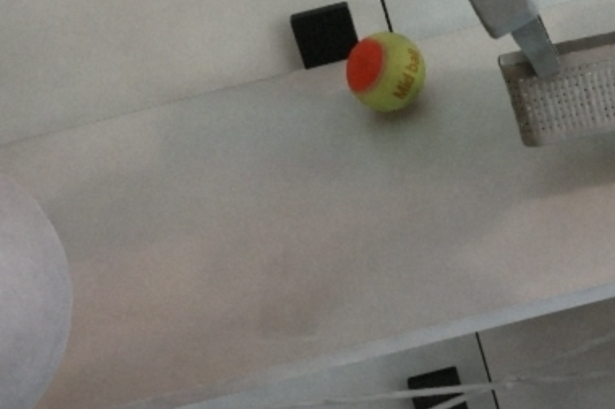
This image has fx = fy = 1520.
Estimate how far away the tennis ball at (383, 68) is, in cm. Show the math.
Real size ≈ 6.5 cm
Edges: (357, 43), (414, 99)
Size in pixels = √((414 − 357)² + (99 − 43)²) = 80 px
Distance from the camera = focal length × real size / size in pixels = 1520 × 6.5 / 80 = 123.5 cm
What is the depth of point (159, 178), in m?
1.252
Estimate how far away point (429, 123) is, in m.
1.238
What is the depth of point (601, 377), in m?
1.611
